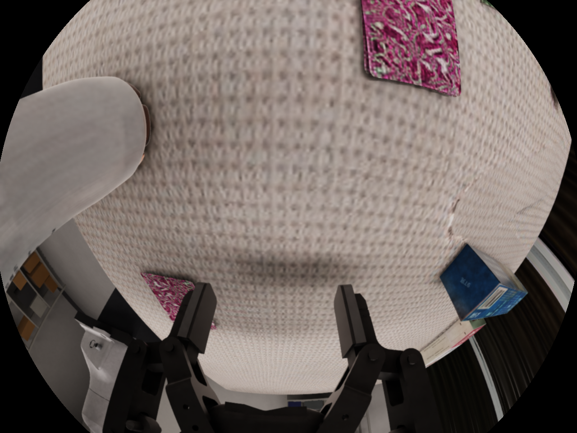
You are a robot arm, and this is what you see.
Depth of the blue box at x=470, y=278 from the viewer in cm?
11.4
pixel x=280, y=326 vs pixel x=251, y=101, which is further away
pixel x=280, y=326
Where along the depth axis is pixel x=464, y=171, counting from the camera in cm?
9.6
